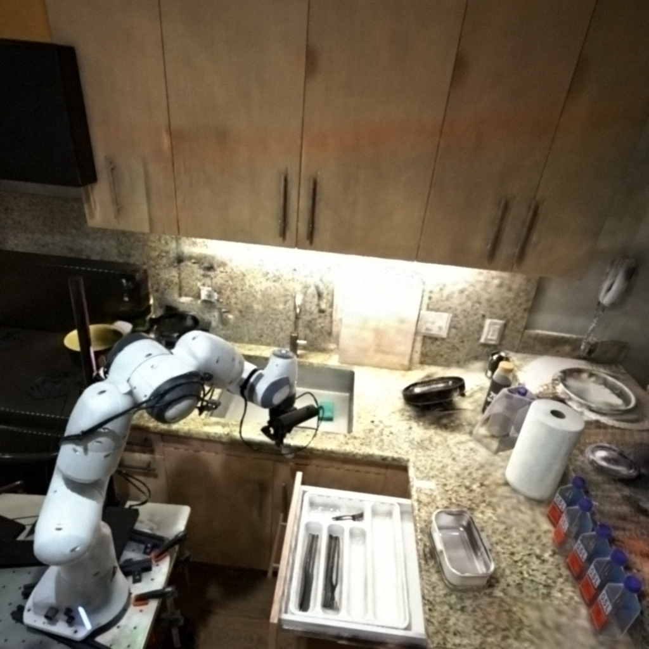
1. What's the range from the camera to the round shallow dish located at (x=581, y=381)? Round it. Tell me briefly.
Close to 1.8 m.
2. Okay, how far behind the spot at pixel (x=263, y=22) does the cutting board located at (x=395, y=306) sit? Round it. Tell me briefly.
Just about 0.7 m.
3. Estimate the distance that separates the cutting board located at (x=395, y=306) and the spot at pixel (x=206, y=18). Round it. Tell me briefly.
My estimate is 1.2 m.
4. I want to know how far the round shallow dish located at (x=581, y=381) is from the cabinet door located at (x=222, y=98). Round it. Tell me briefly.
Around 1.7 m.
5. So how far away from us is the cabinet door located at (x=222, y=98) in this picture? Round it. Tell me briefly.
Estimated at 1.3 m.
